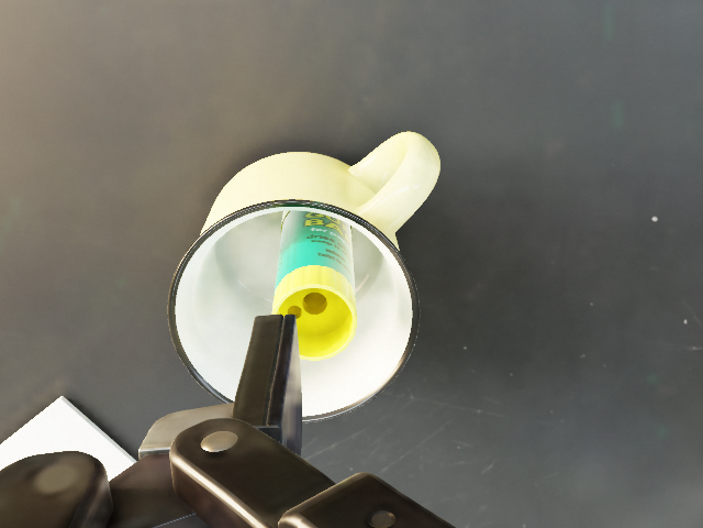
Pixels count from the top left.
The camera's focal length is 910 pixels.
How far does the hand need to go straight ahead to be even with the point at (244,140), in cm? Digits only.
Answer:
25.0
how far should the hand go to the side and up or down to be in front of the point at (45,338)
Answer in cm.
Answer:
18.1 to the left / 12.2 down
What's the lateral misalignment of the point at (244,140) relative to the jaws, in cm?
Answer:
8.0 to the left
would 40 cm of forward travel leave the gripper short of the point at (45,338)
Write 1 for yes and 0 for no.
Answer:
0
